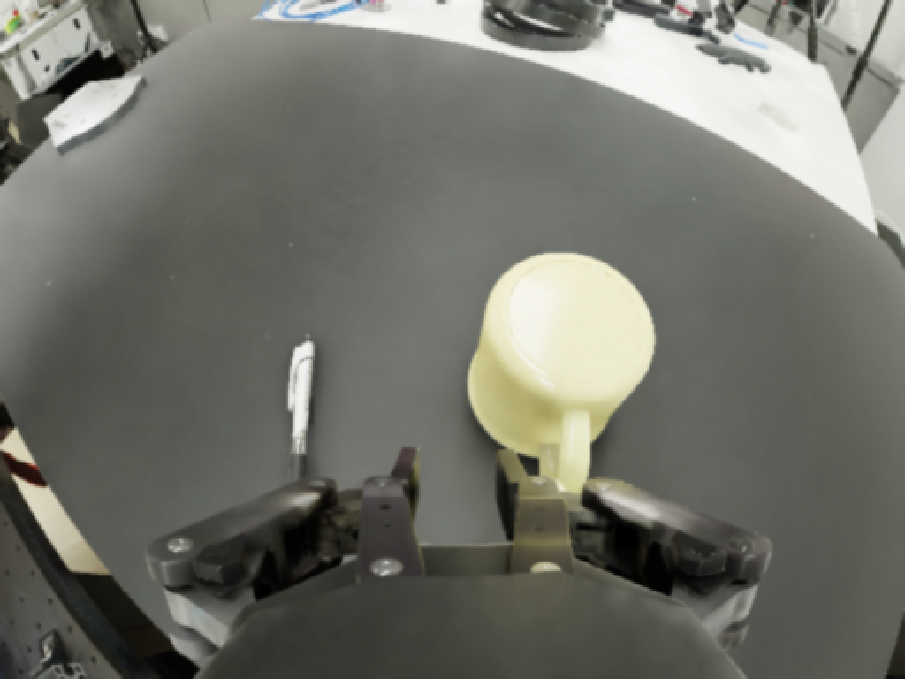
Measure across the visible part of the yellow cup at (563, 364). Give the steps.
Physical size ≈ 7.4 cm
Edge pixels: (484, 321), (625, 398)
Size in pixels = √((625 − 484)² + (398 − 321)²) = 161 px
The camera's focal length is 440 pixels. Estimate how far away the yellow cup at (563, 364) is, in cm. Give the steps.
Depth = focal length × physical size / size in pixels = 440 × 7.4 / 161 = 20.2 cm
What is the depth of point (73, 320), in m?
0.301
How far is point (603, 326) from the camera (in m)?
0.198
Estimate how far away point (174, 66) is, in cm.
54.7
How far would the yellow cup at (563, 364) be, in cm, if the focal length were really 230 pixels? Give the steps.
Depth = focal length × physical size / size in pixels = 230 × 7.4 / 161 = 10.6 cm
